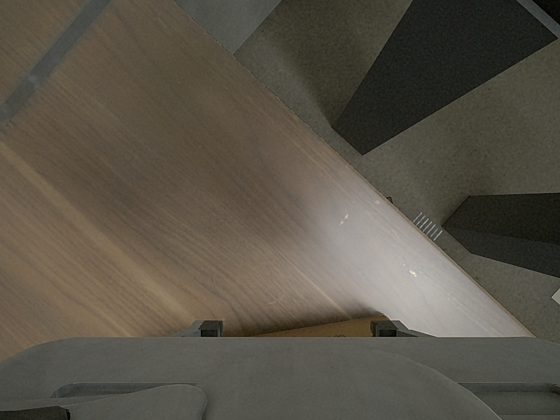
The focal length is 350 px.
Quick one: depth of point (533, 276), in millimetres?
1209 millimetres.

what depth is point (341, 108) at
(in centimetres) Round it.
121 centimetres.

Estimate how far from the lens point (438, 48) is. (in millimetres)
478 millimetres.

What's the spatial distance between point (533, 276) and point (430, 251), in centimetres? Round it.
114 centimetres.

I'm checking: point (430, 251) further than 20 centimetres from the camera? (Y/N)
Y.

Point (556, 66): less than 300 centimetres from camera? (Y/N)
Y.

